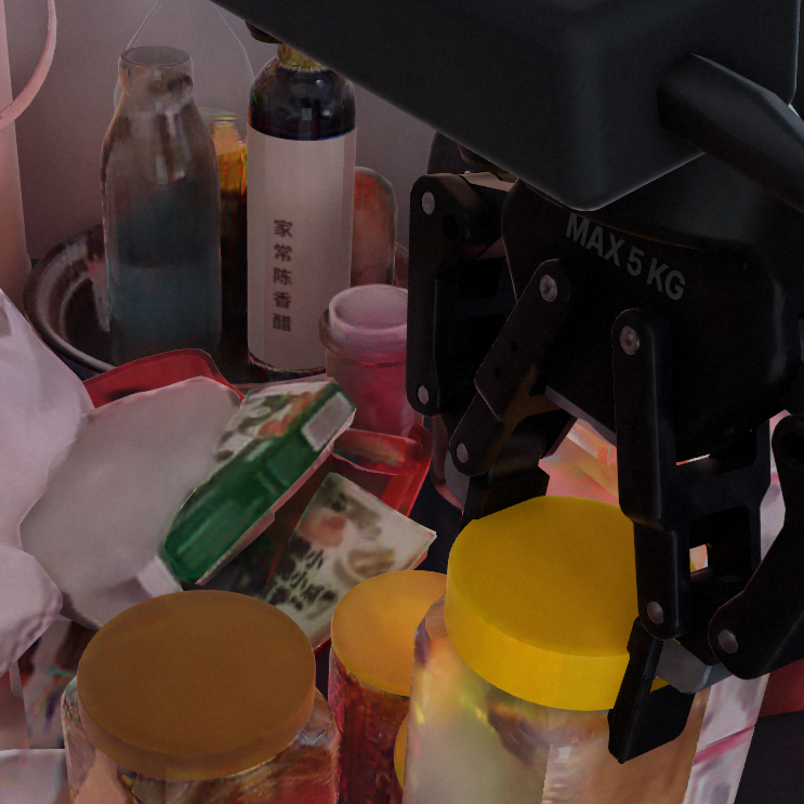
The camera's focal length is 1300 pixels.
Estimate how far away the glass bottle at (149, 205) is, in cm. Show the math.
Physical size ≈ 6.8 cm
Edges: (101, 207), (219, 204)
Size in the image = sqrt((219 - 101)^2 + (207 - 204)^2) = 118 px
Depth = focal length * physical size / size in the image = 1300 * 6.8 / 118 = 74.9 cm
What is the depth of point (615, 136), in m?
0.14
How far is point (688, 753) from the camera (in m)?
0.31
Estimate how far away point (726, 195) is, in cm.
22.0
